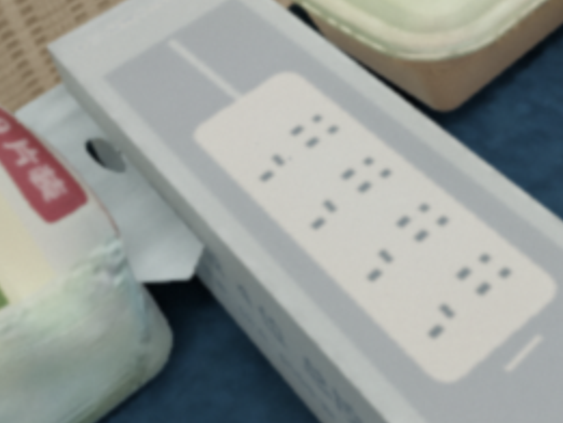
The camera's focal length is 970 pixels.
The white long box at <408, 247> has a depth from the camera of 0.279 meters.
Pixel <264, 46> has a depth from the camera of 0.346 meters.
Pixel <339, 3> has a depth from the camera of 0.364 meters.
Pixel <169, 98> has a depth from the camera of 0.338 meters.
Pixel <354, 365> has a depth from the camera of 0.259 meters.
